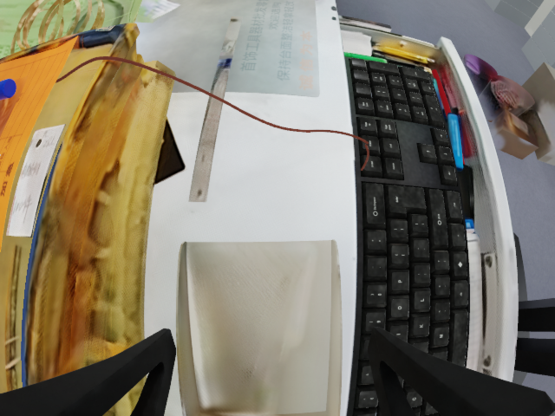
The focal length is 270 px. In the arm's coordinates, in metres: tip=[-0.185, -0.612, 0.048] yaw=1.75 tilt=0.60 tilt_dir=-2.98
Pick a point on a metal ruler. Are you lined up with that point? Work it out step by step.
Metal ruler: pixel (200, 160)
Spot straight below the gripper: (271, 338)
Offset right in the picture ≈ -0.037 m
Offset up in the picture ≈ 0.091 m
Picture right, in the arm's axes = (cos(yaw), sin(yaw)) = (cos(1.75), sin(1.75)) = (-0.178, 0.984)
Picture up, in the arm's axes = (-sin(yaw), cos(yaw)) = (-0.984, -0.178)
Move = offset right × picture right + offset up × picture up = -0.037 × (-0.178, 0.984) + 0.091 × (-0.984, -0.178) = (-0.083, -0.053) m
New position = tip + move = (-0.185, -0.612) + (-0.083, -0.053) = (-0.268, -0.665) m
Distance to move = √((-0.083)² + (-0.053)²) = 0.098 m
Lined up (within 0.02 m)? 0.098 ≥ 0.02, so no
